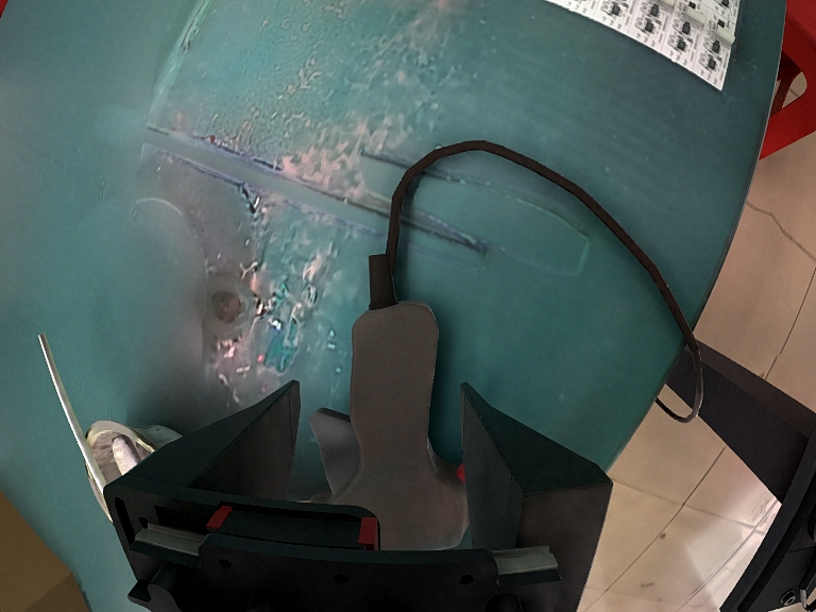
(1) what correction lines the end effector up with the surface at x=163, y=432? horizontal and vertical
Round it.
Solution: left 15 centimeters / down 5 centimeters
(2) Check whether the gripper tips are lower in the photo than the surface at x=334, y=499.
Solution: no
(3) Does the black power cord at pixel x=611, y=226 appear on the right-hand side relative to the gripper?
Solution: yes
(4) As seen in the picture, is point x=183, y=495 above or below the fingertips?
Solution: below
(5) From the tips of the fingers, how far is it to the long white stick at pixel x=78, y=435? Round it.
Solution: 23 centimeters
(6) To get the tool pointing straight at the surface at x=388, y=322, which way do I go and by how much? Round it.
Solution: right 0 centimeters / up 3 centimeters
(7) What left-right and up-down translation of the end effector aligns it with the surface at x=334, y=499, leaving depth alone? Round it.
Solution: left 2 centimeters / down 5 centimeters
